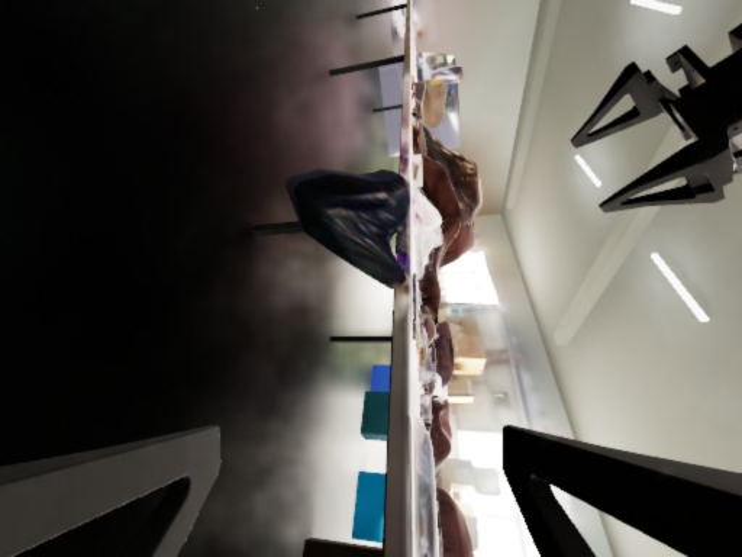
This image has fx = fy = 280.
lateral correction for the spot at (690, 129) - 25.6 cm to the right.
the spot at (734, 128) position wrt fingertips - 27.2 cm to the right, 16.1 cm up, 12.6 cm forward.
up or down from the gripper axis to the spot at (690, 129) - Up.
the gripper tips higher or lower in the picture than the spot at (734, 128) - Lower.
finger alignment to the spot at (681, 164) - 24.7 cm to the right, 13.8 cm up.
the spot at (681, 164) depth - 22.3 cm.
